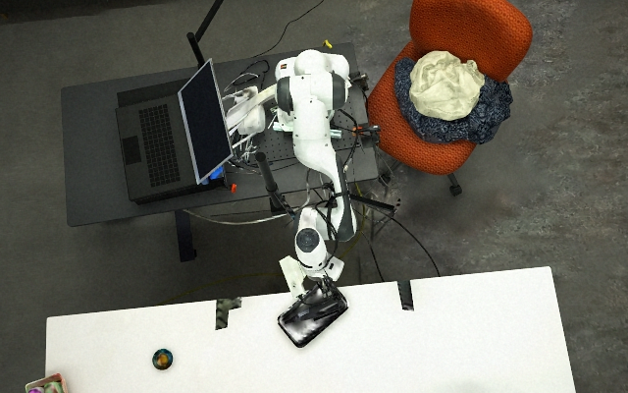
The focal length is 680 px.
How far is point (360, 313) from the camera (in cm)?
242.2
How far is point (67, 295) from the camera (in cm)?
329.0
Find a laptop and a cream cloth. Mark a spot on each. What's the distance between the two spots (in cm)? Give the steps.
Laptop: at (183, 143), depth ≈ 255.8 cm
Cream cloth: at (446, 98), depth ≈ 278.0 cm
Difference in the image plane ≈ 105.6 cm
Depth difference = 278.0 - 255.8 = 22.2 cm
Total distance = sqrt(difference in the image plane^2 + depth difference^2) = sqrt(105.6^2 + 22.2^2) = 107.9 cm
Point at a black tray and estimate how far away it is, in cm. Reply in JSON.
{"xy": [297, 333], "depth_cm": 240.9}
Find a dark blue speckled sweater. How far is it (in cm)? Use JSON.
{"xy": [474, 128], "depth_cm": 278.9}
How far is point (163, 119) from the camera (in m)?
2.59
